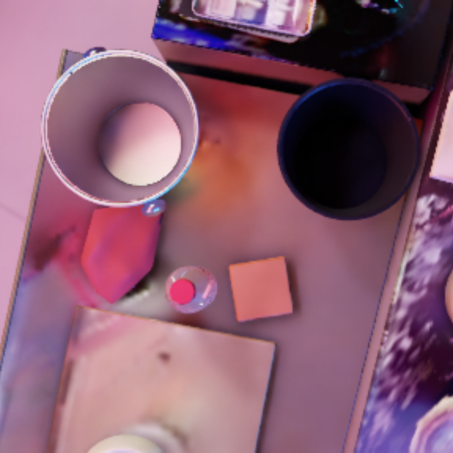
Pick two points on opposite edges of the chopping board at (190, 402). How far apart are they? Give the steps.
True size ≈ 28.3 cm
Opposite edges: (61, 378), (262, 416)
Size in the image = sqrt((262 - 61)^2 + (416 - 378)^2) = 205 px
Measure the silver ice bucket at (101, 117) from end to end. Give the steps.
True size ≈ 19.7 cm
Opposite edges: (84, 199), (155, 57)
Size in the image = sqrt((155 - 84)^2 + (199 - 57)^2) = 159 px
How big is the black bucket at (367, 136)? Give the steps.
True size ≈ 17.8 cm
Opposite edges: (276, 148), (419, 148)
Size in the image = 419 - 276 = 143 px
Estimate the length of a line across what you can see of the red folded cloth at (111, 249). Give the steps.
True size ≈ 9.8 cm
Opposite edges: (85, 243), (153, 260)
Size in the image = sqrt((153 - 85)^2 + (260 - 243)^2) = 70 px
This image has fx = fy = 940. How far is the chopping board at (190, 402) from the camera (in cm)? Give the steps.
Distance = focal length * true size / size in the image = 940 * 28.3 / 205 = 129.8 cm
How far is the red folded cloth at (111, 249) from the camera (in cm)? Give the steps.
Distance = focal length * true size / size in the image = 940 * 9.8 / 70 = 131.6 cm
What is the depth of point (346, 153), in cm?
132.7
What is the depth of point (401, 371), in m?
1.08
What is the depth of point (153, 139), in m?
1.32
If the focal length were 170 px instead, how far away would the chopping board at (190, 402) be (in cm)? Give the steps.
Distance = focal length * true size / size in the image = 170 * 28.3 / 205 = 23.5 cm
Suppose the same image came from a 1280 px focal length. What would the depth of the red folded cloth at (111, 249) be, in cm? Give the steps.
Distance = focal length * true size / size in the image = 1280 * 9.8 / 70 = 179.2 cm
